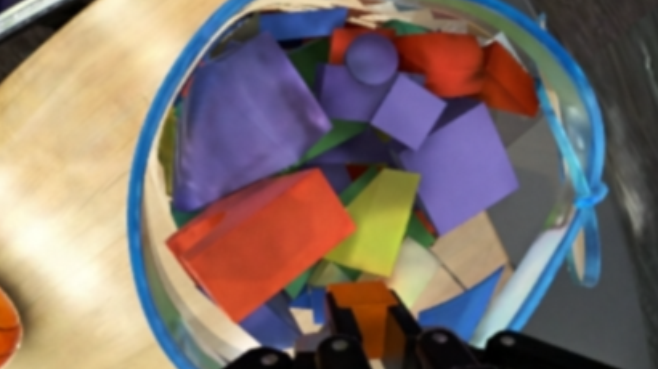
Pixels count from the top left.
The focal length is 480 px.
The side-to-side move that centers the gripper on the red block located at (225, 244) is 4.9 cm to the left.
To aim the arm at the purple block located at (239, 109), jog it 4.5 cm to the left and 6.7 cm up.
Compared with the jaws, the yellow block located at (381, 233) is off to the right.
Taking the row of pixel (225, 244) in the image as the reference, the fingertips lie below it.
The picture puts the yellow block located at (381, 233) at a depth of 30.3 cm.
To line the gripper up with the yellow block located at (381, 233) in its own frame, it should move 4.4 cm to the right and 1.1 cm down.
